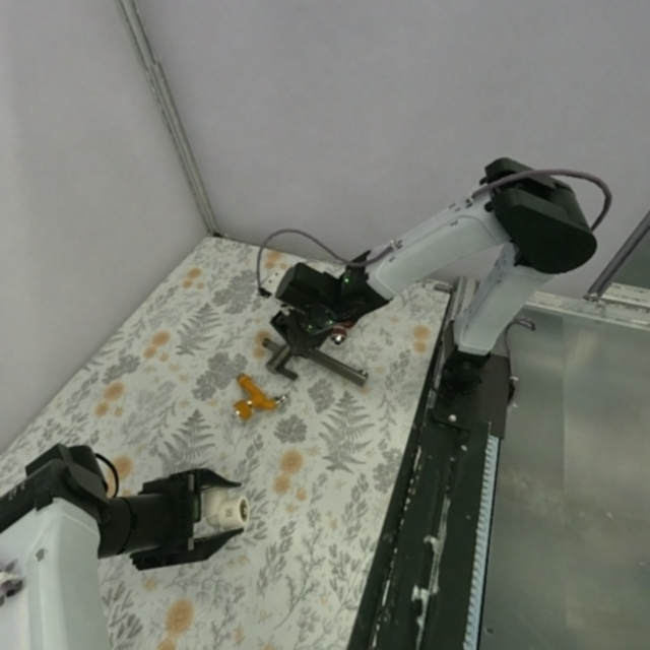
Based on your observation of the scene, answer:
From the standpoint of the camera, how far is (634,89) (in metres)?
0.525

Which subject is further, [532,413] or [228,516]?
[532,413]

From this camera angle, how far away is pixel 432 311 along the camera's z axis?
2.730 feet

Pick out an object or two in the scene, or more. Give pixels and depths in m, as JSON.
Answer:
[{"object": "orange water faucet", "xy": [241, 412], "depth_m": 0.665}, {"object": "grey metal faucet", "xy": [330, 365], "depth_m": 0.730}]

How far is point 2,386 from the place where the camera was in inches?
25.68

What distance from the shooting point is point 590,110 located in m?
0.560

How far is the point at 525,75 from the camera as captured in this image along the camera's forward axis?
0.557 m

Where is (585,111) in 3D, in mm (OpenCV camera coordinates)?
(413, -339, 564)

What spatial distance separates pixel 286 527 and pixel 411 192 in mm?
694

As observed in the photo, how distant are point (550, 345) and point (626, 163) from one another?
354mm

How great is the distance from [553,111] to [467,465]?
0.603m

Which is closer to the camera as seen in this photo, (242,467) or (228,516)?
(228,516)

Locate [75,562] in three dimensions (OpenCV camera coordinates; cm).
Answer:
(-17.7, 16.8, 25.2)

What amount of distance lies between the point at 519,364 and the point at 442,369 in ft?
0.524

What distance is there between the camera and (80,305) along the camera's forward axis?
2.478 feet

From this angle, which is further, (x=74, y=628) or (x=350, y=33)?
(x=350, y=33)

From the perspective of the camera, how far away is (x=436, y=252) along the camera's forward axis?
438 millimetres

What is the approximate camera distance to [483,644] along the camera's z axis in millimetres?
476
